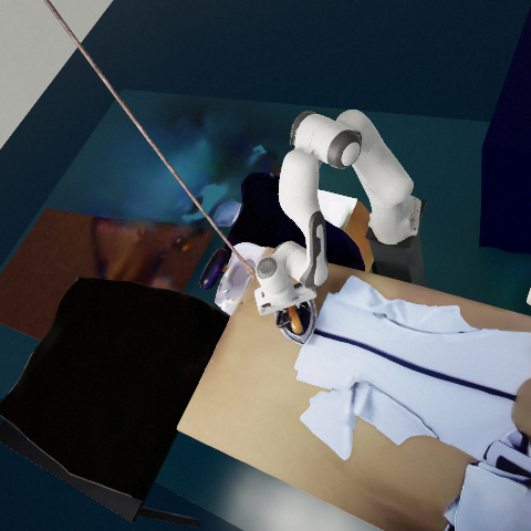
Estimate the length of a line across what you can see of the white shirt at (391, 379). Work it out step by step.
Real size ≈ 68.5 cm
Edges: (299, 353), (513, 415)
Size in pixels = sqrt((513 - 299)^2 + (415 - 353)^2) = 223 px
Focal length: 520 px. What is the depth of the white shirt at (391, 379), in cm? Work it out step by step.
Distance from the camera = focal length * real size / size in pixels = 520 * 68.5 / 223 = 159.7 cm
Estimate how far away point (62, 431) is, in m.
2.08
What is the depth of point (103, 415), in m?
2.04
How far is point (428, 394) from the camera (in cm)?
163.8
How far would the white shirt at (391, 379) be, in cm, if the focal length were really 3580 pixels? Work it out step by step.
Distance from the camera = focal length * real size / size in pixels = 3580 * 68.5 / 223 = 1099.7 cm
